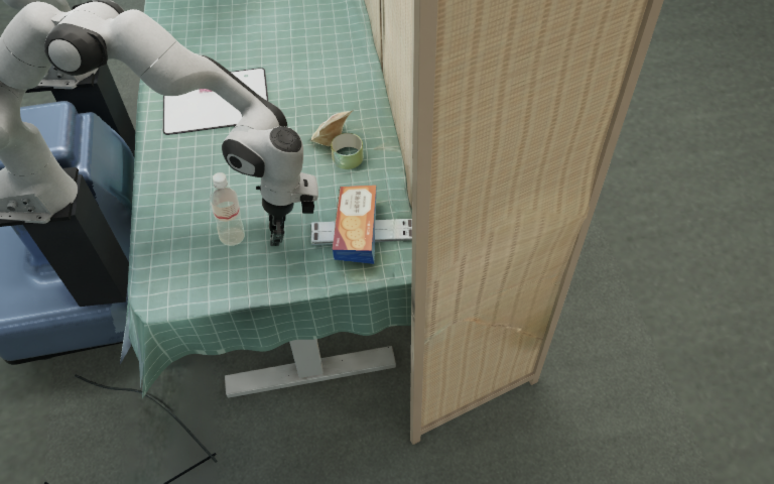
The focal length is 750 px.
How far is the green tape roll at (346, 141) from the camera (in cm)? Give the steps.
Actual span: about 10.1 cm
Edges: (345, 133), (348, 169)
Apparent span = sqrt((348 - 345)^2 + (169 - 133)^2) = 36 px
Depth = focal length * actual span / apparent span = 750 * 10.1 / 36 = 210.4 cm
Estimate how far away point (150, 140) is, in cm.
208.7
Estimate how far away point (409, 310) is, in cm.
187.3
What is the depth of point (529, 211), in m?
1.595
